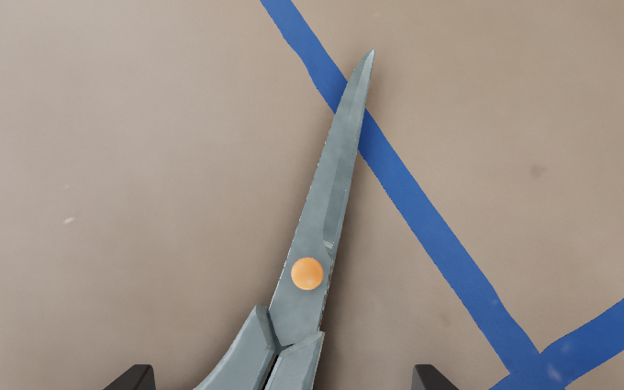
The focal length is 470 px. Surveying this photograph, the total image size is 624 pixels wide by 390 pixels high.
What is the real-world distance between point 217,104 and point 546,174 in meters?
0.116

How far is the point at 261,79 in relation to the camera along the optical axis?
0.573 ft

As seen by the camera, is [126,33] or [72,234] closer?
[72,234]

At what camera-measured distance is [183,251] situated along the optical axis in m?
0.159

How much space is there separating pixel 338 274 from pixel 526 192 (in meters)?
0.066

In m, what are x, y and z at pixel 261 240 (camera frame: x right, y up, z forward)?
(-0.017, -0.015, 0.157)

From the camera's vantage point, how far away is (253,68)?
0.176 meters

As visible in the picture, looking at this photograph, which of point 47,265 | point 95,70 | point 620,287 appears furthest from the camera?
point 95,70

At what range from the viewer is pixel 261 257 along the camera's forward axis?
0.511 feet

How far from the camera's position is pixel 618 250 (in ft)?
0.476

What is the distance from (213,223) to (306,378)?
5.9cm

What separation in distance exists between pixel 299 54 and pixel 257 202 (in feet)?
0.191

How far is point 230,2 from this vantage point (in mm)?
186

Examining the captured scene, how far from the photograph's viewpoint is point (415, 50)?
0.171 metres

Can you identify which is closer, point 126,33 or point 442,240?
point 442,240

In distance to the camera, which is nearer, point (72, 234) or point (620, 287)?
point (620, 287)

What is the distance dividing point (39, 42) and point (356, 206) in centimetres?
14.6

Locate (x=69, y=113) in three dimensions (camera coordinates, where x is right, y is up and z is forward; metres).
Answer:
(-0.093, 0.031, 0.179)

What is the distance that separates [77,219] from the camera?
16.6 centimetres

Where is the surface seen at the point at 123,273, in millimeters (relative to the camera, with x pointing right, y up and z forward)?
(-64, -27, 159)

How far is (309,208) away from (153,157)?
0.063 m

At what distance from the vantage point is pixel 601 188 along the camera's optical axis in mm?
151

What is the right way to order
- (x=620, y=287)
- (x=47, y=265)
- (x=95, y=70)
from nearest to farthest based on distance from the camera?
(x=620, y=287) → (x=47, y=265) → (x=95, y=70)
